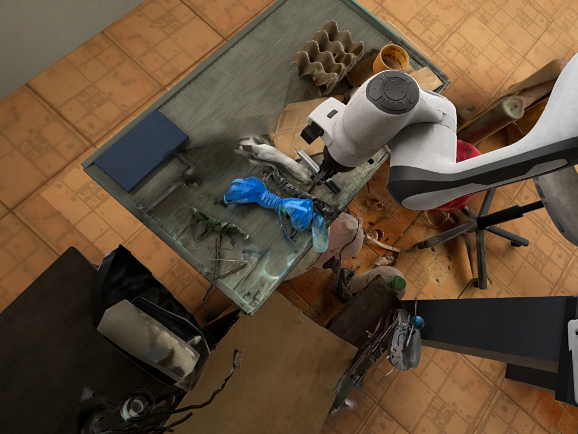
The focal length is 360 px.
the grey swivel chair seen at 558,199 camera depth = 102 cm.
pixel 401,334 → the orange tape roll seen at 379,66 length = 78 cm.
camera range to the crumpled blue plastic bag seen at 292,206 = 77 cm.
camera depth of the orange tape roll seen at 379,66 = 90 cm.
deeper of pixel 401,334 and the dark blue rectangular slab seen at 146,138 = Pixel 401,334.
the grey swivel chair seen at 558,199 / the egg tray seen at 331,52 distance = 77 cm.
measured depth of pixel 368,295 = 119 cm.
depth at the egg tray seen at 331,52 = 88 cm.
